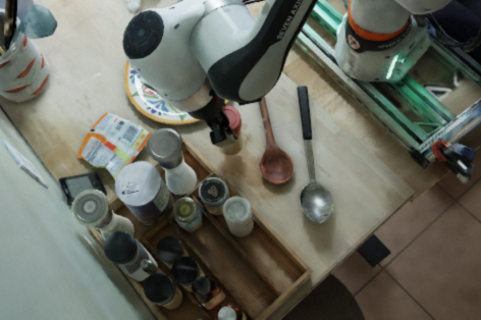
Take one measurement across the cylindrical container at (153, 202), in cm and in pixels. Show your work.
True span ≈ 8.1 cm
Edges: (126, 205), (160, 175)
Span in the image = √((160 - 126)² + (205 - 175)²) = 45 px
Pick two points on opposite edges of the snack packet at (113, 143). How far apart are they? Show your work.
True span ≈ 11.8 cm
Edges: (99, 168), (127, 120)
Span in the image = √((127 - 99)² + (168 - 120)²) = 56 px
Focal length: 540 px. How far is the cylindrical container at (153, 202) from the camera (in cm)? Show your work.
Distance = focal length × true span / span in the image = 540 × 8.1 / 45 = 97.2 cm
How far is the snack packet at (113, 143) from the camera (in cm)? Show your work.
Distance = focal length × true span / span in the image = 540 × 11.8 / 56 = 113.8 cm
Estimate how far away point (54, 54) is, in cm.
129.5
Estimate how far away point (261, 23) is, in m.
0.66
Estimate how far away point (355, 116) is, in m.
1.19
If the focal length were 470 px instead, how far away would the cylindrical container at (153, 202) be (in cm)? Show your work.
Distance = focal length × true span / span in the image = 470 × 8.1 / 45 = 84.6 cm
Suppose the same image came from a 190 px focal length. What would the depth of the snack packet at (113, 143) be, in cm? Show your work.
Distance = focal length × true span / span in the image = 190 × 11.8 / 56 = 40.0 cm
